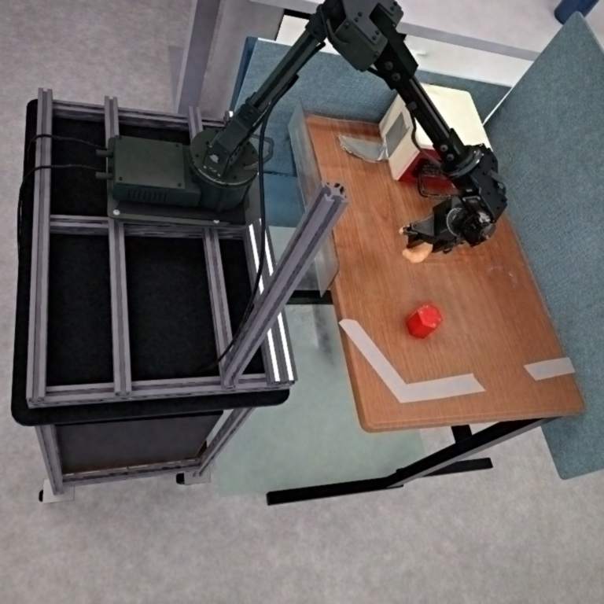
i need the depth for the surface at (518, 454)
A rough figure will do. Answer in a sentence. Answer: In camera coordinates, the surface at (518, 454) has a depth of 1.6 m.
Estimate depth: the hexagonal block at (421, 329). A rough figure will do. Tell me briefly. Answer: The depth of the hexagonal block at (421, 329) is 0.8 m.
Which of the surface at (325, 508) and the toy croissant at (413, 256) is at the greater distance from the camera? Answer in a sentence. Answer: Of the surface at (325, 508) and the toy croissant at (413, 256), the one sitting further away is the surface at (325, 508).
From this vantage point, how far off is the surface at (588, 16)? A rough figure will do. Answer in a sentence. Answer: By my estimate, the surface at (588, 16) is 1.6 m from the camera.
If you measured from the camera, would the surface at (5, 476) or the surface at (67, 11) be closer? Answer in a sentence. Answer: Comparing the surface at (5, 476) and the surface at (67, 11), the smaller distance from the camera belongs to the surface at (5, 476).
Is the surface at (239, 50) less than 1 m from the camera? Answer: no
